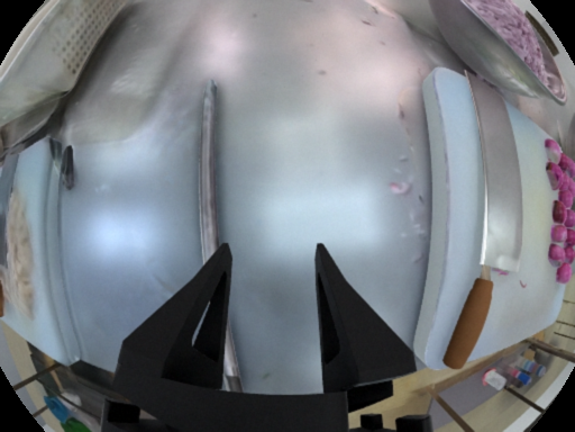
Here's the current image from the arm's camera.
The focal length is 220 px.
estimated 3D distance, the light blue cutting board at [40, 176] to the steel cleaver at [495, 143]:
585mm
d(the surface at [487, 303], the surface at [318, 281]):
176mm
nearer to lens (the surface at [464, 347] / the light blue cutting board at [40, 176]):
the surface at [464, 347]
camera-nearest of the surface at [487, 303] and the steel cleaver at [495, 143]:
the surface at [487, 303]
